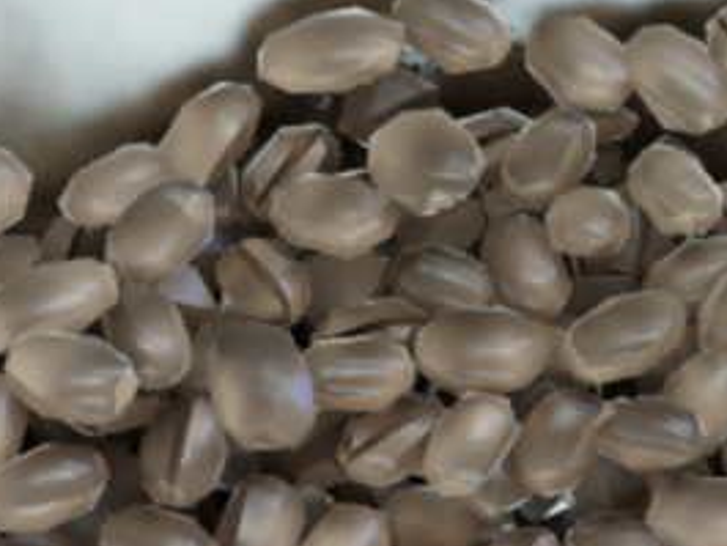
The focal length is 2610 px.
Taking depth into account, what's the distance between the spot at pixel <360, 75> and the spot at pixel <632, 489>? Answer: about 1.7 in
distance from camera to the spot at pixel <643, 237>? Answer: about 8.9 in
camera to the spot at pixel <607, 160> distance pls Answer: about 9.0 in
